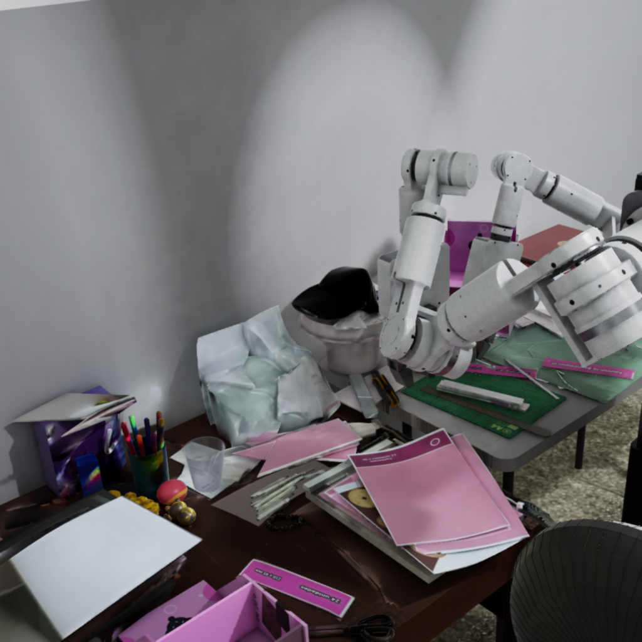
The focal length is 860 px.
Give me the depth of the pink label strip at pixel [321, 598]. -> ~4.8 feet.
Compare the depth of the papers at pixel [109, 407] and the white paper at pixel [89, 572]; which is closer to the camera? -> The white paper.
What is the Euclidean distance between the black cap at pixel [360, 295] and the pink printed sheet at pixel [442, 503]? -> ~1.9 feet.
